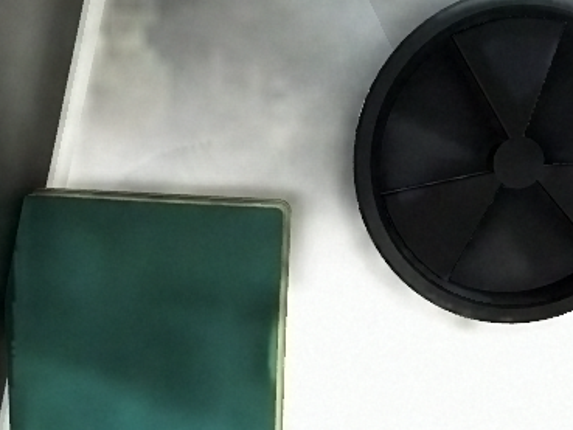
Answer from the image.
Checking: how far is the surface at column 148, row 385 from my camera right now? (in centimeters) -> ~18.9 centimeters
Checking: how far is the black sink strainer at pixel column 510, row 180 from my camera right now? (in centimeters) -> ~18.8 centimeters
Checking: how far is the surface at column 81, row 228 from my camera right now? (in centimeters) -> ~18.6 centimeters
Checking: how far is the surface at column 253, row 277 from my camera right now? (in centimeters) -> ~18.5 centimeters
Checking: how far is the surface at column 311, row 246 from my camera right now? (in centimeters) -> ~20.3 centimeters
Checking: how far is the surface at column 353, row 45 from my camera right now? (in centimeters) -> ~19.8 centimeters
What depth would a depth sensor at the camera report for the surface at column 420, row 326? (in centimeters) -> ~20.4 centimeters
